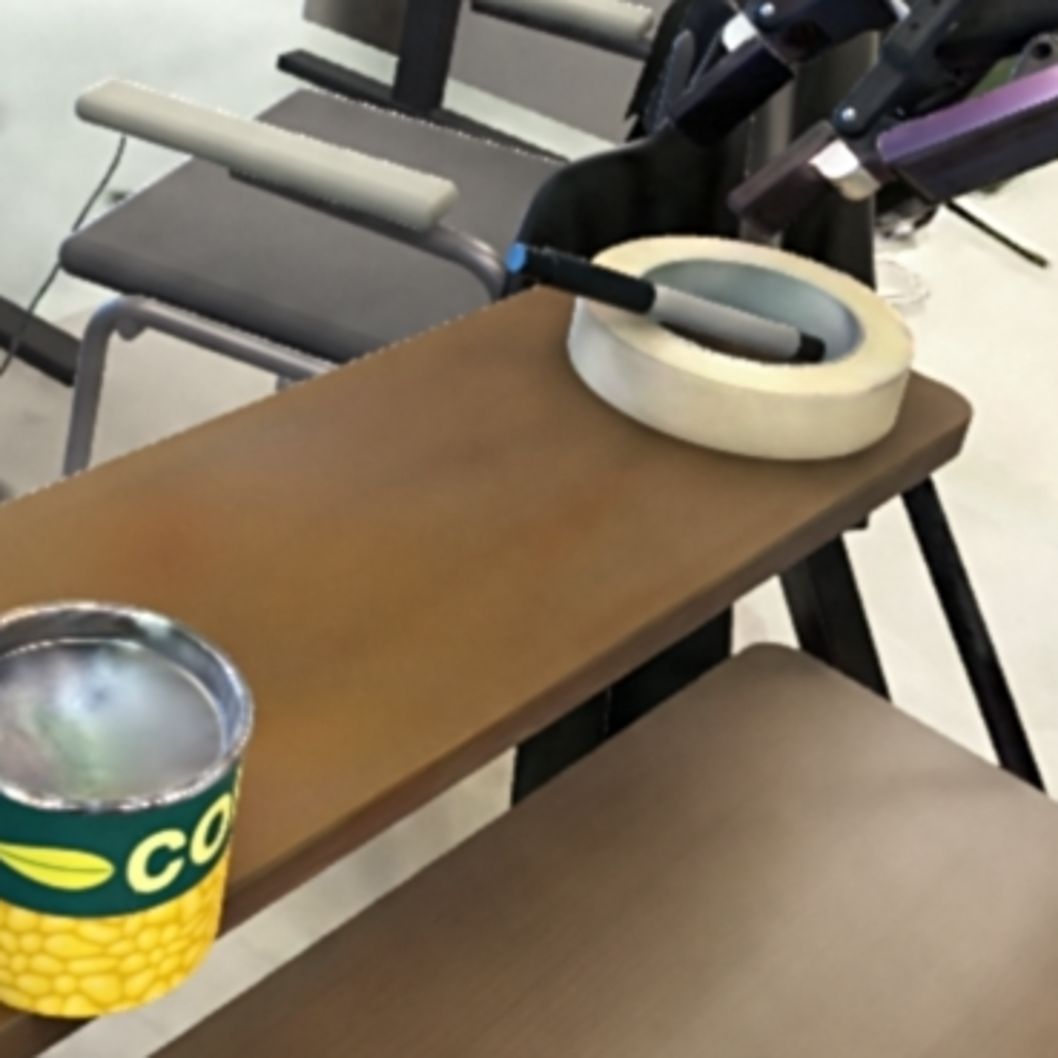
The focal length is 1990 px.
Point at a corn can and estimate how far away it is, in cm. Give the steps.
Location: (107, 887)
Edge pixels: (39, 1011), (107, 602)
Span in the image = √((107 − 39)² + (1011 − 602)²) = 415 px
Real span ≈ 8.4 cm
Distance = focal length × real span ÷ span in the image = 1990 × 8.4 ÷ 415 = 40.3 cm
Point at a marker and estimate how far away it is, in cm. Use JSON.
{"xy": [758, 339], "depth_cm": 67.5}
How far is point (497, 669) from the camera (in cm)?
51.9
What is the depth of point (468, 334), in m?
0.688
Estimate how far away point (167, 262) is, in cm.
150.1
